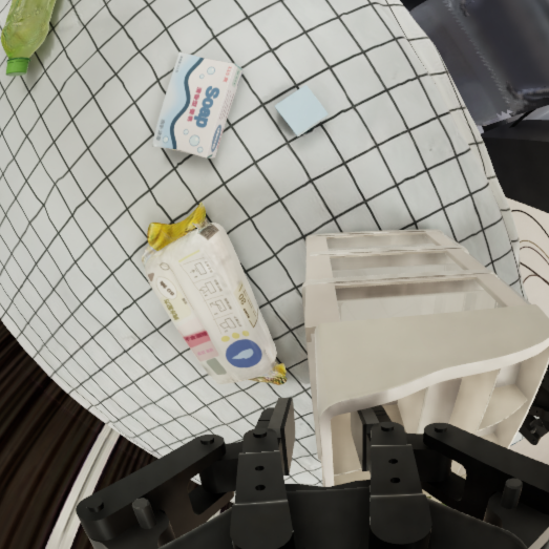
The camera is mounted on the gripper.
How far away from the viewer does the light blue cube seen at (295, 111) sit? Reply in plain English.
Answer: Looks like 26.0 centimeters.
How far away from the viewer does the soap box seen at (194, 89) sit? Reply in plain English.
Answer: Looks like 25.9 centimeters.
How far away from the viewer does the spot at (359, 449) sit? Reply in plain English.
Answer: Looks like 11.2 centimeters.
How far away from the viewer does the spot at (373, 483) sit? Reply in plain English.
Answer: Looks like 6.0 centimeters.
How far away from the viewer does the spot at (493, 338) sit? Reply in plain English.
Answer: Looks like 13.2 centimeters.
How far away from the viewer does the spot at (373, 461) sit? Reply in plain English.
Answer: Looks like 6.9 centimeters.
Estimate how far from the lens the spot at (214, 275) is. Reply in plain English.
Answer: About 31.1 centimeters.
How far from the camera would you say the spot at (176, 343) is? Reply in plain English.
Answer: Looks like 41.1 centimeters.
